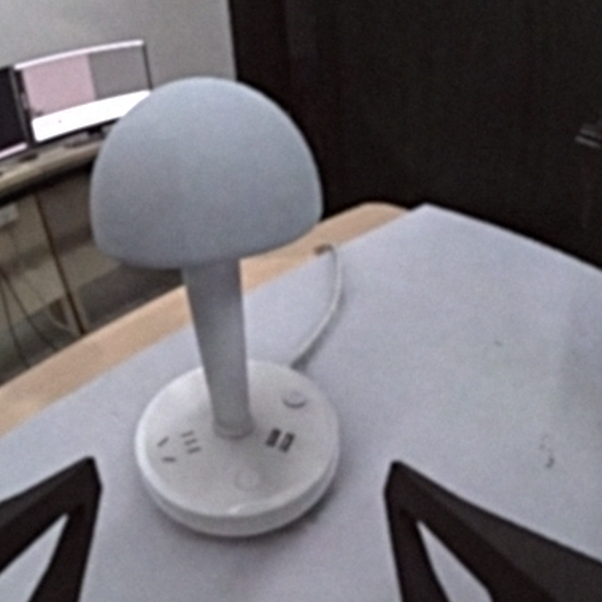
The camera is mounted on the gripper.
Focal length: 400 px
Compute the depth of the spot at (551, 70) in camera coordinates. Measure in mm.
around 997 mm
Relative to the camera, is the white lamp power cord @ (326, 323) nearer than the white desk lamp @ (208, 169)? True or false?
false
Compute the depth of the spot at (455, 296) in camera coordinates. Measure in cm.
around 40.2 cm
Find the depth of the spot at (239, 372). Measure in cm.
around 18.2 cm
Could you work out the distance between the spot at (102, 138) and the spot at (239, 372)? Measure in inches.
around 57.0 in
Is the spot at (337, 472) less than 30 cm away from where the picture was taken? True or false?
true
